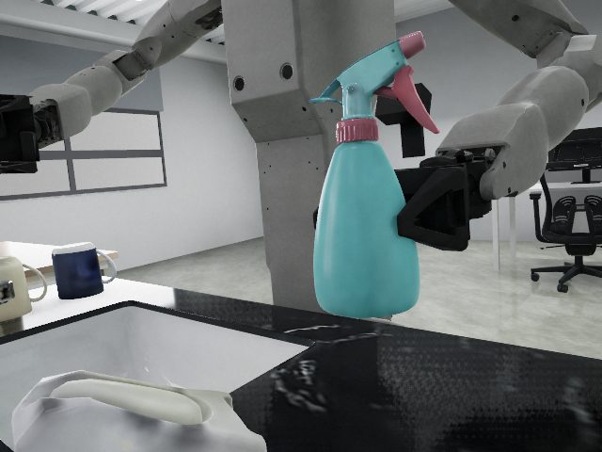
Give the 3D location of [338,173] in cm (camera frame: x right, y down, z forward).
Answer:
(2.7, -3.8, 33.3)

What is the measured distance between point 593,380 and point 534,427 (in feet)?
0.34

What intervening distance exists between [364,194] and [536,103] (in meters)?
0.38

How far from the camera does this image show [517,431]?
335 mm

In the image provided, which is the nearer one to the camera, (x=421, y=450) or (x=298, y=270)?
(x=421, y=450)

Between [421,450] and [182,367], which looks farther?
[182,367]

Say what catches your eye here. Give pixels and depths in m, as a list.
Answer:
- turquoise spray bottle [367,277]: 0.318 m
- navy mug [79,259]: 0.832 m

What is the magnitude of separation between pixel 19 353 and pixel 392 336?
544mm

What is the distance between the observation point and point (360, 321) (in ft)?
1.96

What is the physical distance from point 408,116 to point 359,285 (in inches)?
6.63

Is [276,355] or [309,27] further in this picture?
[309,27]

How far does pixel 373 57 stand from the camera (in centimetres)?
33.0

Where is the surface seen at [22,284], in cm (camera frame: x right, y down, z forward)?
(-46.4, 9.8, 75.8)

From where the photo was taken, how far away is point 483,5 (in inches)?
30.00

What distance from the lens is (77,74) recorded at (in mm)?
1083

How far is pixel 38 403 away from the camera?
0.26 m

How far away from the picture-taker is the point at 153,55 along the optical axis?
122.4cm

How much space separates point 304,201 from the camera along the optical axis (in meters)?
0.90
